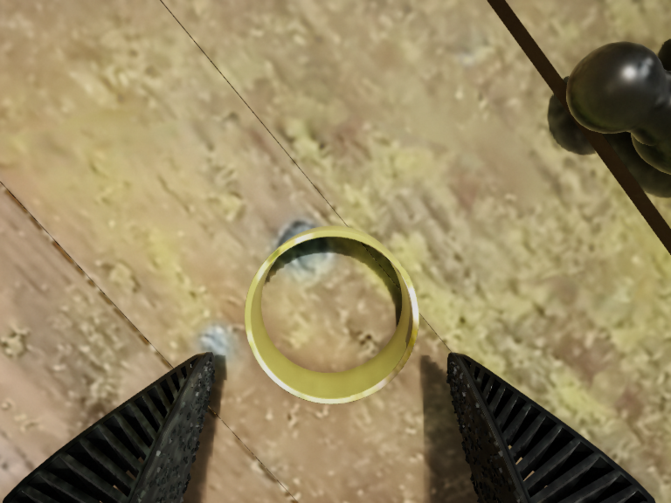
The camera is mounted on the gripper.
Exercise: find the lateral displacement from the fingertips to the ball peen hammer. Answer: right: 75 mm
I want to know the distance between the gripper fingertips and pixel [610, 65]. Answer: 107 mm
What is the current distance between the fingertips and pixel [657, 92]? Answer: 111 mm
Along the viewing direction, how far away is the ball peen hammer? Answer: 121 mm
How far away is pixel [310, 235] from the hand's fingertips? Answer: 30 mm
